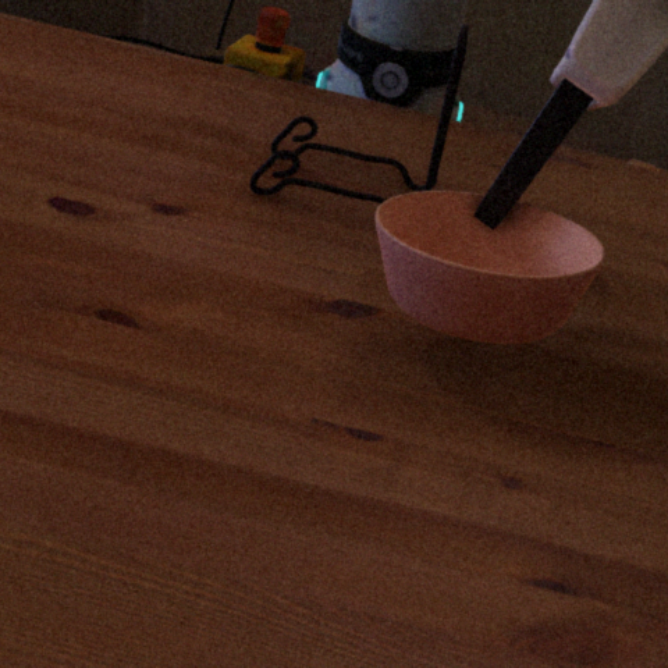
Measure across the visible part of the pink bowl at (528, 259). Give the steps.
True size ≈ 11.2 cm
Edges: (379, 247), (585, 289)
Size in the image = √((585 − 379)² + (289 − 247)²) = 210 px
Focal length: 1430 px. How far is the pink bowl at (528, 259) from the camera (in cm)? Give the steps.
Depth = focal length × true size / size in the image = 1430 × 11.2 / 210 = 76.3 cm
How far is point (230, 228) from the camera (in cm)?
91.2
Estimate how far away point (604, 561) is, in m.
0.670
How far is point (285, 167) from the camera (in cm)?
102.1
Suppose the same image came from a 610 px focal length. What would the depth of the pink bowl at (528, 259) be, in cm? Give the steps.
Depth = focal length × true size / size in the image = 610 × 11.2 / 210 = 32.5 cm
